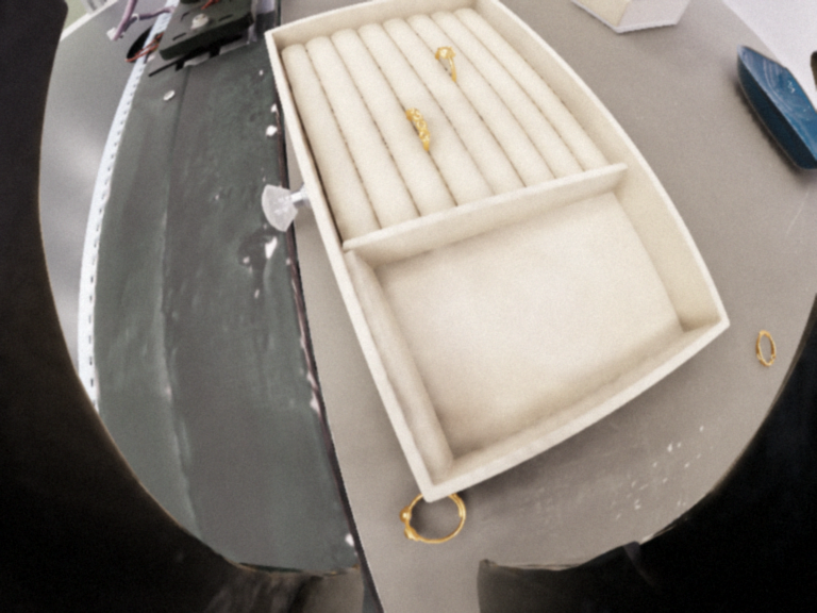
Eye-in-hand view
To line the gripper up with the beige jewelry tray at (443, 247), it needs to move 1cm right.
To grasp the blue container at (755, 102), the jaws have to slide right.
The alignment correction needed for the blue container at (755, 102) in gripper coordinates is 30cm right and 24cm up.
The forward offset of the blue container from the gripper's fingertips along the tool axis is 9cm.
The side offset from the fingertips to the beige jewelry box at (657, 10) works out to 21cm right.
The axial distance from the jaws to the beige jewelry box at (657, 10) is 11cm.
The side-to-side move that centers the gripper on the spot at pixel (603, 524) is 8cm right.
